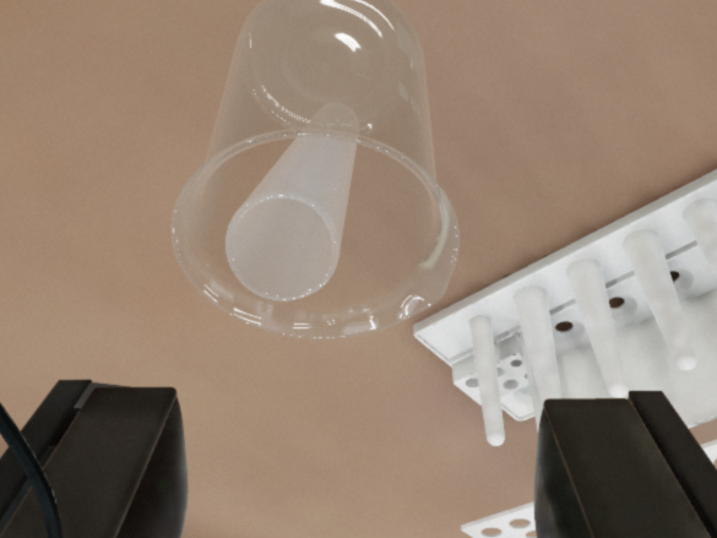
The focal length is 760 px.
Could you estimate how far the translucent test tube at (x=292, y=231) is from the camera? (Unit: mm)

159 mm

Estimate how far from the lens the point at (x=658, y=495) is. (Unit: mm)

79 mm

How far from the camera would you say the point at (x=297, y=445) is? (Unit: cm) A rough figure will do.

46 cm

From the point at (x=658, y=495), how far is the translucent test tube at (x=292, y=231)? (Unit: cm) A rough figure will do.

10 cm

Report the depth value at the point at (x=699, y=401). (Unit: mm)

330 mm

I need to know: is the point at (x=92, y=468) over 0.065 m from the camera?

yep

